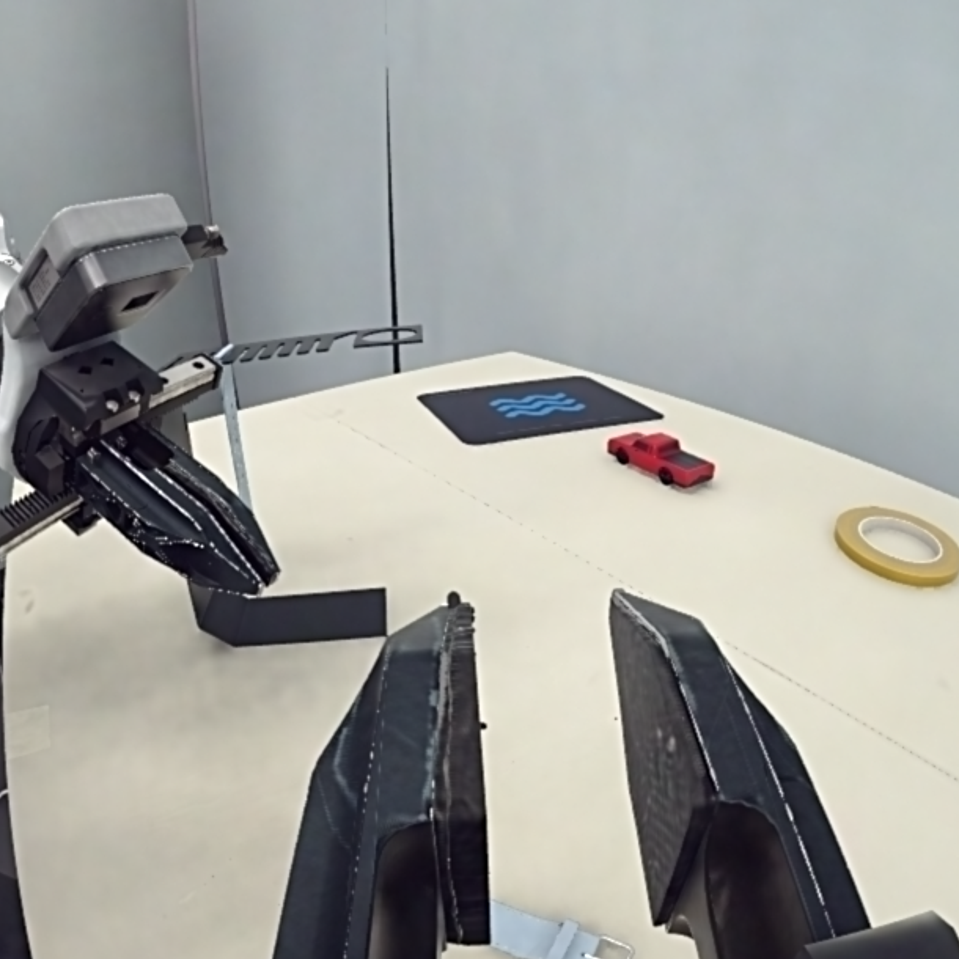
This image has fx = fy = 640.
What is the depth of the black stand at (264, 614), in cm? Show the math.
Physical span: about 12.1 cm
Edges: (193, 612), (386, 620)
Apparent span = sqrt((386 - 193)^2 + (620 - 612)^2) = 193 px
Depth = focal length * physical span / apparent span = 640 * 12.1 / 193 = 40.1 cm
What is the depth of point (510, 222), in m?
1.09
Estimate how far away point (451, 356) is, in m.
1.37
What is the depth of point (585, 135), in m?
0.88
